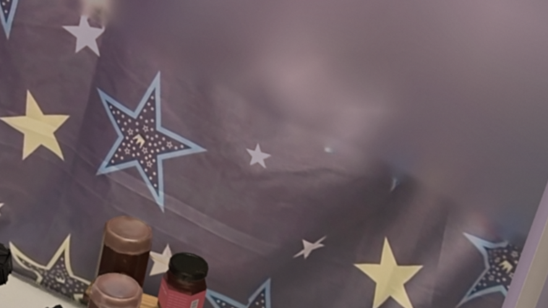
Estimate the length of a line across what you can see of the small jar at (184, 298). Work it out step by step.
True size ~ 6.6 cm
Edge pixels: (159, 292), (203, 303)
Size in the image = sqrt((203 - 159)**2 + (303 - 292)**2) = 45 px
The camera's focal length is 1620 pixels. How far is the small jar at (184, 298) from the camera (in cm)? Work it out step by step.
Distance = focal length * true size / size in the image = 1620 * 6.6 / 45 = 237.6 cm
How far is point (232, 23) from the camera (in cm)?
222.5
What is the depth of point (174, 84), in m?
2.308
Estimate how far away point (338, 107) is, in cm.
222.7
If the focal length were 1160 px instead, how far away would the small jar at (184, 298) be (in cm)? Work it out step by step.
Distance = focal length * true size / size in the image = 1160 * 6.6 / 45 = 170.1 cm
